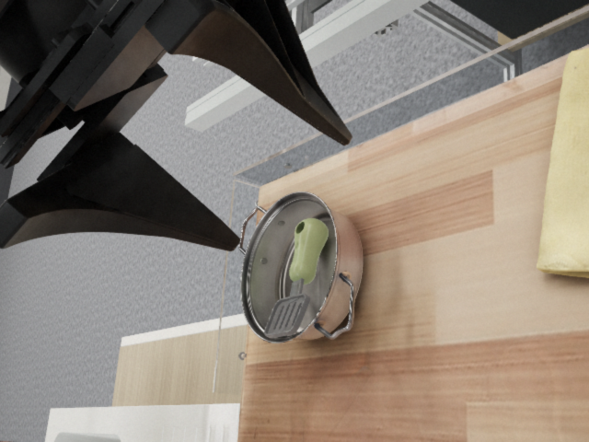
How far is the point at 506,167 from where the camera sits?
0.366 m

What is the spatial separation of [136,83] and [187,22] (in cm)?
8.6

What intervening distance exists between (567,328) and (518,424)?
0.163 feet

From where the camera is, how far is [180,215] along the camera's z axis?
1.087ft

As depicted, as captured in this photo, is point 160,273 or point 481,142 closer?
point 481,142

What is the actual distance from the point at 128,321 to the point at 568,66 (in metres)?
1.907

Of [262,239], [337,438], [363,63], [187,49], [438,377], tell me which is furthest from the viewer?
[363,63]

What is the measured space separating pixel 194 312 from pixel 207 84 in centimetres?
67.9

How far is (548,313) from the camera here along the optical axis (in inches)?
12.86

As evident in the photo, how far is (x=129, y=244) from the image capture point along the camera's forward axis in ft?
7.325

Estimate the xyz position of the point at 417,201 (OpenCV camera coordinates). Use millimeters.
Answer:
(71, -11, 412)

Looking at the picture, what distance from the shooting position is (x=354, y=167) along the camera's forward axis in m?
0.465

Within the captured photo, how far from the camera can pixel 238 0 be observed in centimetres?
28.7

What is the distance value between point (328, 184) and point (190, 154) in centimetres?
160.4

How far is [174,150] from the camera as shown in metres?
2.137

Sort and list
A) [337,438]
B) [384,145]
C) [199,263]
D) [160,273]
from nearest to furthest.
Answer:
[337,438] < [384,145] < [199,263] < [160,273]

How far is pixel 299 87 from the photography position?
0.979ft

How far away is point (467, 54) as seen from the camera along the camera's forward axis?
1.259m

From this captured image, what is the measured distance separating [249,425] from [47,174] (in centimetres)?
25.1

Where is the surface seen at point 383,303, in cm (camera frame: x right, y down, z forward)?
(5.1, 4.8, 41.3)

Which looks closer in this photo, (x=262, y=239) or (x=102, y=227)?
(x=102, y=227)

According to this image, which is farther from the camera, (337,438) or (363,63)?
(363,63)

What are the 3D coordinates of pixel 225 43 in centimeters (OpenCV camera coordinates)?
(-2.4, -6.1, 24.7)
